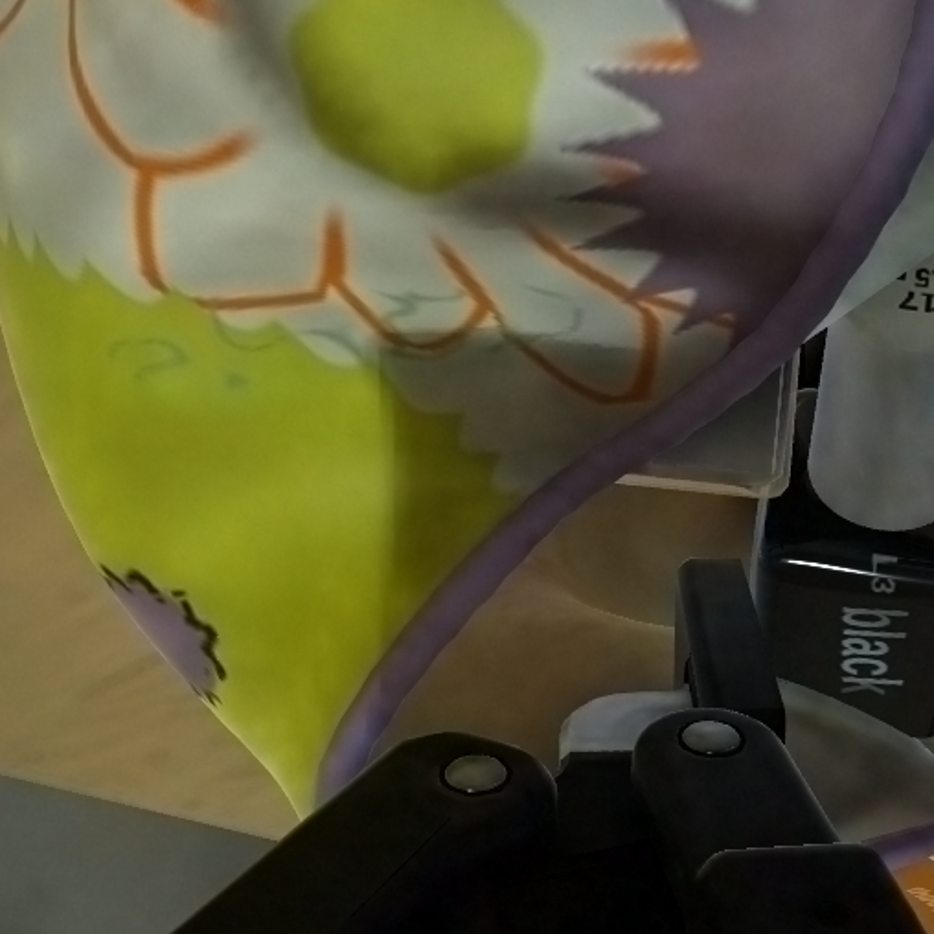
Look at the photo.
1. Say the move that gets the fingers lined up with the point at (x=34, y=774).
0.21 metres to the left / 0.17 metres down
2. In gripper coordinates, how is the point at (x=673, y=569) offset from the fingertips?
0.02 metres to the left / 0.02 metres down / 0.07 metres forward
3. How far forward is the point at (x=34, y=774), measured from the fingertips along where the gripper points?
0.28 metres
